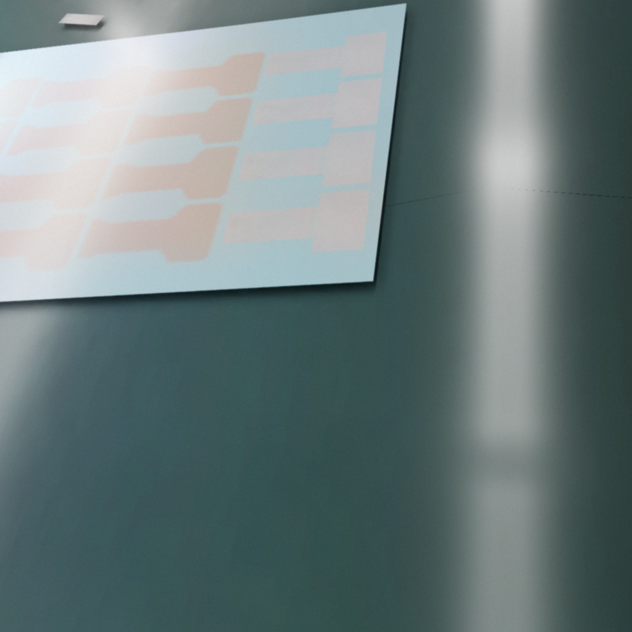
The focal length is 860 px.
Checking: how far is pixel (226, 517) from my camera right now? Give it in cm. Digits only. Answer: 14.0
Is the pale sticker sheet at (355, 108) nearer the camera than pixel (63, 20), or is it the reverse? Answer: pale sticker sheet at (355, 108)
Depth to pixel (324, 281), please. Give it in cm. Digits only. Answer: 16.7
Quick check: how far is the light blue sticker sheet at (159, 142) from the pale sticker sheet at (355, 108)? Give it in cm. Digits only. Answer: 4.8
How far are pixel (216, 181) and pixel (324, 281) from each other? Give it in cm. Digits only. Answer: 4.2
Give me the depth of the light blue sticker sheet at (159, 142). Give it in cm. Digits only. Answer: 20.7
